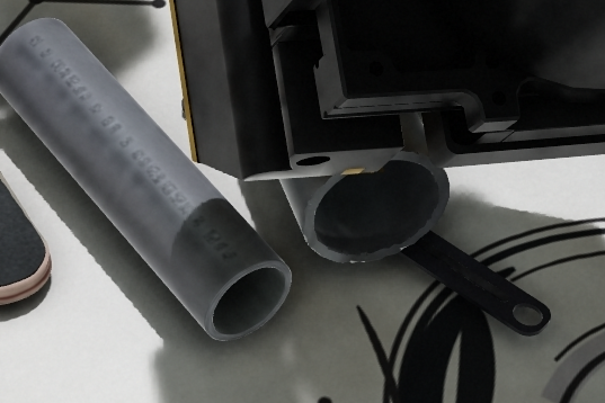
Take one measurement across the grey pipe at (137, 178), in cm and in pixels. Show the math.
True size ≈ 2.1 cm
Edges: (102, 210), (175, 145)
Size in the image = √((175 - 102)² + (210 - 145)²) = 98 px
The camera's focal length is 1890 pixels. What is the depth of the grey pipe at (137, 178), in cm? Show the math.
Distance = focal length · true size / size in the image = 1890 · 2.1 / 98 = 40.5 cm
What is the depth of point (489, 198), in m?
0.43
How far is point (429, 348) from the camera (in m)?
0.40
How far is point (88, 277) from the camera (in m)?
0.41
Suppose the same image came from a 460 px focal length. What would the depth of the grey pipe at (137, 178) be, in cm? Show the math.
Distance = focal length · true size / size in the image = 460 · 2.1 / 98 = 9.9 cm
